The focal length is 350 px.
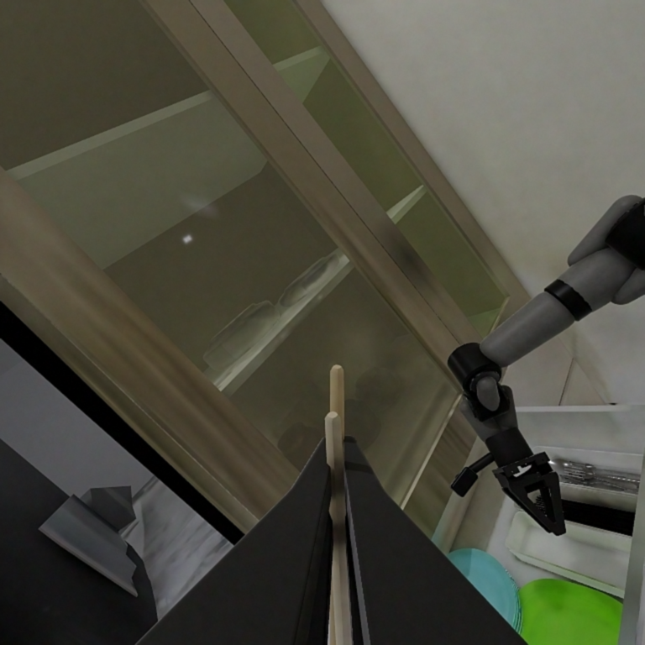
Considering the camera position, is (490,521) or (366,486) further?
(490,521)

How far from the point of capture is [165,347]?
55.6 cm

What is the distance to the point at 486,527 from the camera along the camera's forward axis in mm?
894

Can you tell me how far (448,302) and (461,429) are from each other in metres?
0.32

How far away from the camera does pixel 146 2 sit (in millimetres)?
680

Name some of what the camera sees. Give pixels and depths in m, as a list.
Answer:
- cupboard door (312, 71): 0.874 m
- white tray (632, 464): 0.759 m

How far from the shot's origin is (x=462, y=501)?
971 mm

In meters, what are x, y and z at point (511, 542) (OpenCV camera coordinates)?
(0.421, 0.490, 0.787)

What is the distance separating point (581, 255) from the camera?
19.32 inches

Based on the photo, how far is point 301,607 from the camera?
0.04m

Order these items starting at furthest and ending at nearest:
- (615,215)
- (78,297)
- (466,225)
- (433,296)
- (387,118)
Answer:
(466,225)
(387,118)
(433,296)
(78,297)
(615,215)

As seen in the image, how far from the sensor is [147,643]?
1.58 inches

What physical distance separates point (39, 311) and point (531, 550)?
1.04 m

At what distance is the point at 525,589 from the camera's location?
701mm

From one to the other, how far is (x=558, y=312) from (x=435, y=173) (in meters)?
0.68

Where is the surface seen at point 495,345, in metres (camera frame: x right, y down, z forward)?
(0.256, 0.034, 0.523)

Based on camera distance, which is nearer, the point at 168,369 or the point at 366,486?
the point at 366,486

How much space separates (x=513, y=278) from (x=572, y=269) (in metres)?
0.67
